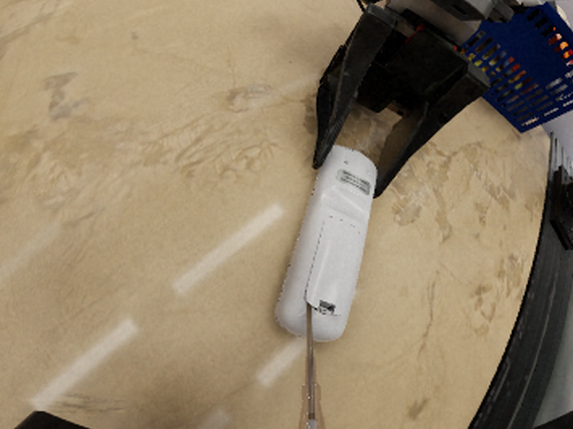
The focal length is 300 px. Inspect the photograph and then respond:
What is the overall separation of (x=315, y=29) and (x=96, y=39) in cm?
23.9

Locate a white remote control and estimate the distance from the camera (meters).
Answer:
(342, 197), 0.205 meters

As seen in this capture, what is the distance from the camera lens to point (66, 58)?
19.6cm

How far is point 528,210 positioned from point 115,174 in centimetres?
48.2

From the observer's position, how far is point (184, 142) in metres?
0.203

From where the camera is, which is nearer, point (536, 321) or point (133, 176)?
point (133, 176)

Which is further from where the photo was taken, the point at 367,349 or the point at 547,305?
the point at 547,305

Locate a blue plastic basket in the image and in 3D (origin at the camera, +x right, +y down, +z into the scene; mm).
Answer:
(539, 68), at (373, -225, 301)

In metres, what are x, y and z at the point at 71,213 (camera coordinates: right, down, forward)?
(-0.136, -0.002, 0.159)

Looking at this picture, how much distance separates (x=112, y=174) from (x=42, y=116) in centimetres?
8.8

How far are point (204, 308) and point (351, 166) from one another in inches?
5.46

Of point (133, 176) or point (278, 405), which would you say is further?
point (133, 176)

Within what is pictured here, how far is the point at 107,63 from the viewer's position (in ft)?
0.678

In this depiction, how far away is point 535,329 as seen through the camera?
0.820 feet

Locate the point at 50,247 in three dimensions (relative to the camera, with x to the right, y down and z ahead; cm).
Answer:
(-14.6, 1.9, 14.7)

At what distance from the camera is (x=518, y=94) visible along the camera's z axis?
1.177 ft

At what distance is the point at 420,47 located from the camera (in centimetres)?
16.9

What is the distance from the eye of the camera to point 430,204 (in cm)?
25.9

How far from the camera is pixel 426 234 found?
24.3 cm

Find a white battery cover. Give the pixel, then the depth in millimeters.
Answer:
(338,234), 188 millimeters
